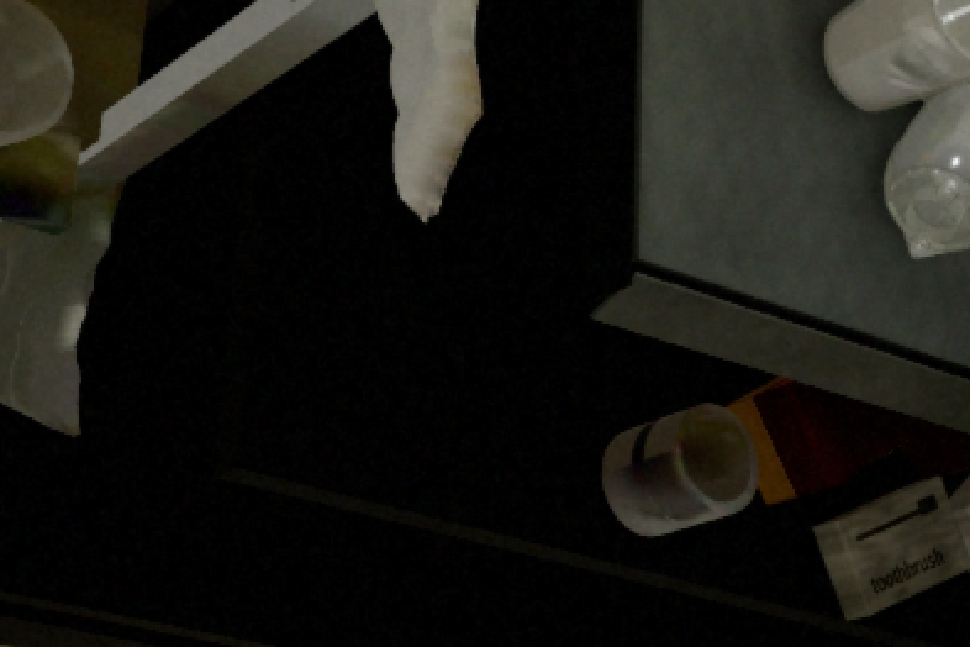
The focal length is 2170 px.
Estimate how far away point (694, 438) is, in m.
1.692
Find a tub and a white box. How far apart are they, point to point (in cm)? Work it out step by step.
Tub: at (892, 67), depth ≈ 119.7 cm
White box: at (882, 537), depth ≈ 181.3 cm
Gap in the image plane ≈ 32.8 cm
Depth gap = 181.3 − 119.7 = 61.6 cm
Straight-line distance = √(gap in the image plane² + depth gap²) = √(32.8² + 61.6²) = 69.8 cm
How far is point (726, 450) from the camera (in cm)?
167.9
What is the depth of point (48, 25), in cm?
135.3
